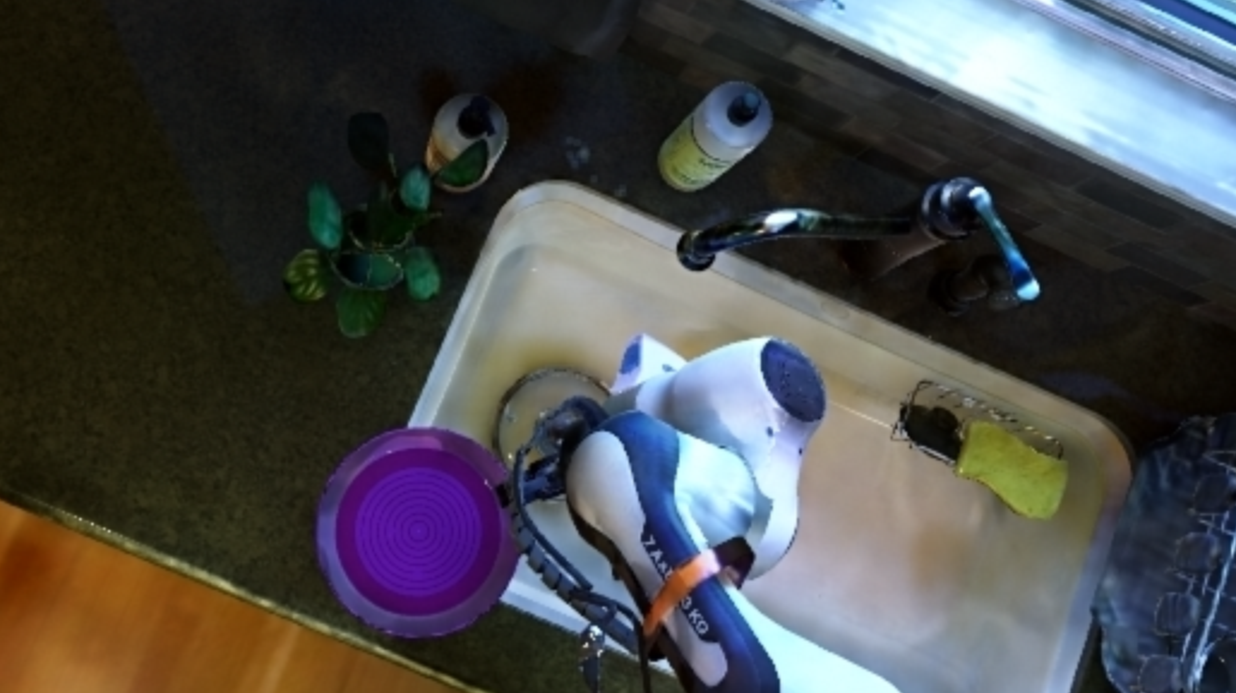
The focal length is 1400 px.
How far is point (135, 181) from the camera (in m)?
1.333
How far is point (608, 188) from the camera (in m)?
1.400
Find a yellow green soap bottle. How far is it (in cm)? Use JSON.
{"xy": [714, 149], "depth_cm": 126.2}
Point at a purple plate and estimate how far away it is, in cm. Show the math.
Position in the image: (373, 516)
Edges: (399, 429), (431, 637)
Apparent size = √((431 - 399)² + (637 - 429)²) = 210 px
Real size ≈ 18.7 cm
Depth = focal length × real size / apparent size = 1400 × 18.7 / 210 = 124.7 cm
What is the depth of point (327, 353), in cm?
133.7
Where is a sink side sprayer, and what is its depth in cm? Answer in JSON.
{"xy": [992, 281], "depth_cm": 131.6}
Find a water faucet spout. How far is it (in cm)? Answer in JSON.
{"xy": [826, 224], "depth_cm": 117.7}
